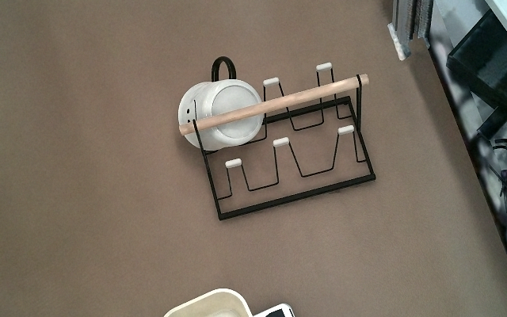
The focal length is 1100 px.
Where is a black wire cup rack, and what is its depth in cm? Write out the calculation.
Location: (253, 172)
Edge pixels: (204, 160), (361, 118)
Size in the image = √((361 - 204)² + (160 - 118)²) = 163 px
Real size ≈ 23.2 cm
Depth = focal length × real size / size in the image = 1100 × 23.2 / 163 = 156.6 cm
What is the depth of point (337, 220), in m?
1.537
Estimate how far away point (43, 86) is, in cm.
165.0
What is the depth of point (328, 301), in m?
1.494
